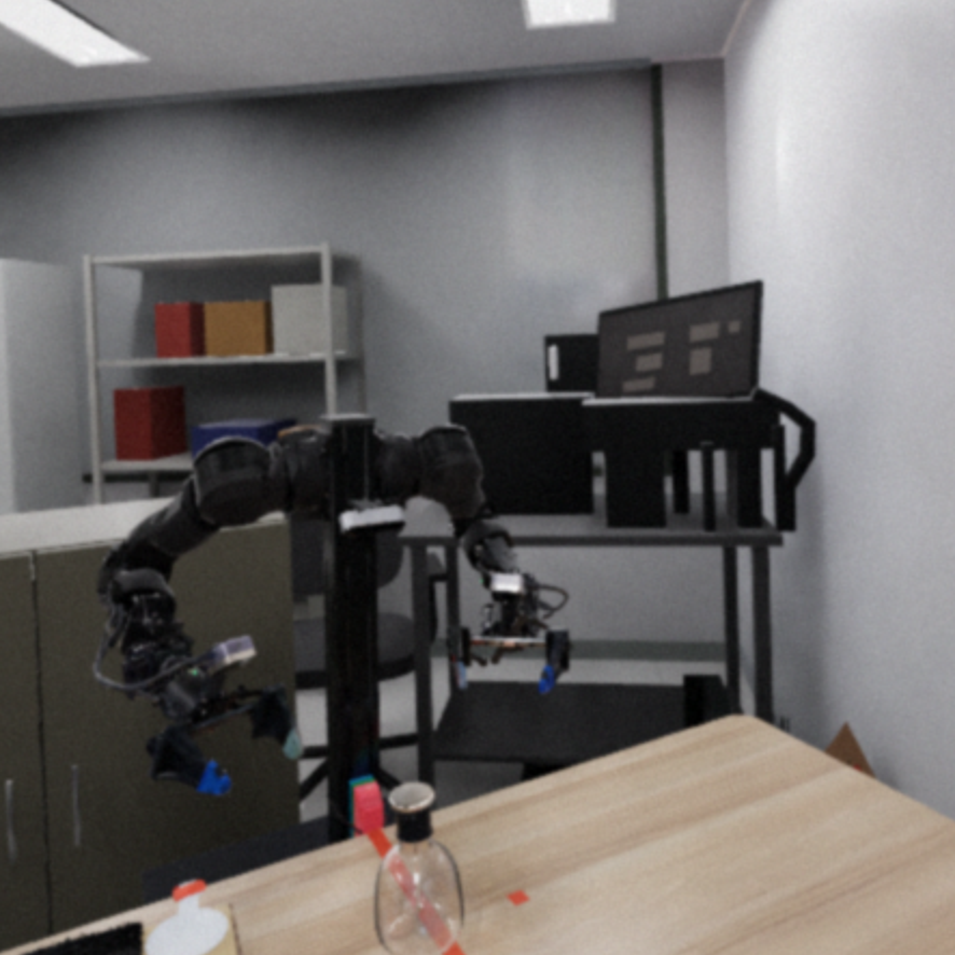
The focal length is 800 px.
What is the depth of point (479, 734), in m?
2.375
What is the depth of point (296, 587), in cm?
268.7
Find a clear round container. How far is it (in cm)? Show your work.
Pixel: (430, 912)
Edge pixels: (375, 900), (462, 900)
Apparent size = 462 - 375 = 87 px
Real size ~ 9.2 cm
Distance from the camera = focal length * real size / apparent size = 800 * 9.2 / 87 = 84.6 cm
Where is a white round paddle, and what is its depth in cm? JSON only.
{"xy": [208, 925], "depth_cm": 75.1}
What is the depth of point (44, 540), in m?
1.498
